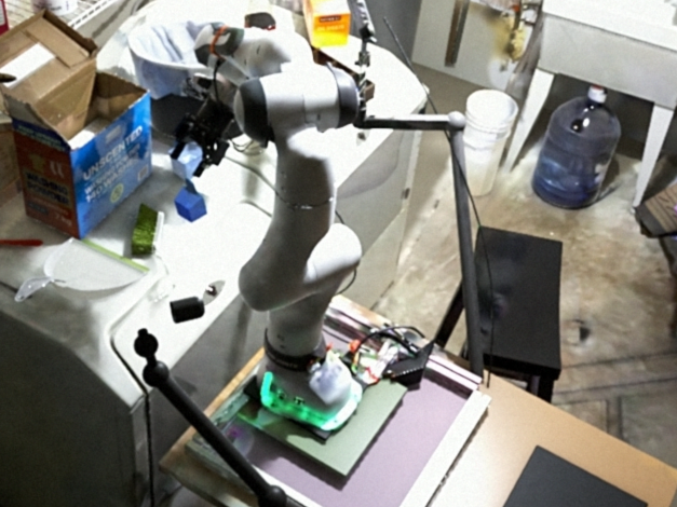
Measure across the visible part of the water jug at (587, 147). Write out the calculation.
Actual size ≈ 25.8 cm
Edges: (545, 134), (612, 156)
Size in the image = √((612 - 545)² + (156 - 134)²) = 71 px
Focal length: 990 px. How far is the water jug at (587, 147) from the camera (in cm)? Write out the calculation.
Depth = focal length · actual size / size in the image = 990 · 25.8 / 71 = 359.7 cm
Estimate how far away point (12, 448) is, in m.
2.409
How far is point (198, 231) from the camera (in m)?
2.278
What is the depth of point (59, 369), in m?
2.049
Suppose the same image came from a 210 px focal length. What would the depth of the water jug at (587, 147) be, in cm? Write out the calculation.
Depth = focal length · actual size / size in the image = 210 · 25.8 / 71 = 76.3 cm
